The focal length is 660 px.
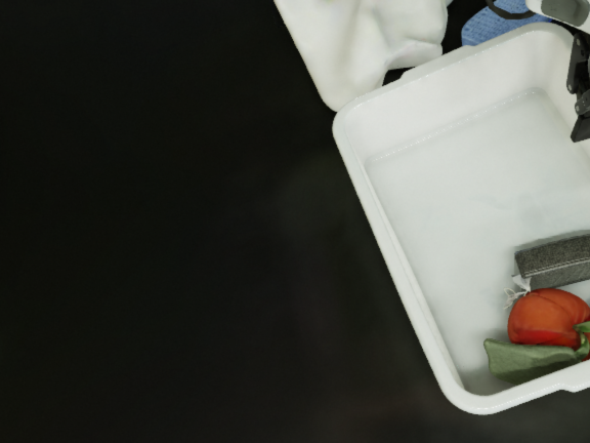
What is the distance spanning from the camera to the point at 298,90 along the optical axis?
89.4 centimetres

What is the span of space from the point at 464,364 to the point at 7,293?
0.592m

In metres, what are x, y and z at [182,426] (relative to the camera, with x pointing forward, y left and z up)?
(0.737, 0.126, -0.229)

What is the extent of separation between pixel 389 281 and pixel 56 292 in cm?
43.2

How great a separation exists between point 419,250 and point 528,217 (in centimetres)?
12.2

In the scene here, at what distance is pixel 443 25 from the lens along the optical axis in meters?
0.820

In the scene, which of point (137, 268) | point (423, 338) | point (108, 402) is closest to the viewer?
point (423, 338)

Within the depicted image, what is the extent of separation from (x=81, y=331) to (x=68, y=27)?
20.84 inches

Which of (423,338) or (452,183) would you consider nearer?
(423,338)

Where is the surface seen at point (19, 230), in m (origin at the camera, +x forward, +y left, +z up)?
(0.915, 0.387, -0.012)

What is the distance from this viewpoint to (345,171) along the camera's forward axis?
0.823m

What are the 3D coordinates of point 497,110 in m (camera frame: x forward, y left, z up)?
(0.800, -0.241, 0.133)

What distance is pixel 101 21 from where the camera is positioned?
41.48 inches

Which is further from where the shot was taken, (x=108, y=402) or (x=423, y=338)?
(x=108, y=402)

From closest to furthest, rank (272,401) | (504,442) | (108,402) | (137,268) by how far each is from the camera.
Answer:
(504,442) < (272,401) < (108,402) < (137,268)

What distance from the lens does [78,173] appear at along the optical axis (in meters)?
0.931

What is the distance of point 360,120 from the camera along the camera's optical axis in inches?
29.73

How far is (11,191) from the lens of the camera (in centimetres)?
94.9

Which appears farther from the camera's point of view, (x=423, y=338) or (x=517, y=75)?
(x=517, y=75)

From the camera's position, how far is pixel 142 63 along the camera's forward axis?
0.991 meters

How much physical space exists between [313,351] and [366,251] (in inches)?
5.11

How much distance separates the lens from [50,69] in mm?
1037
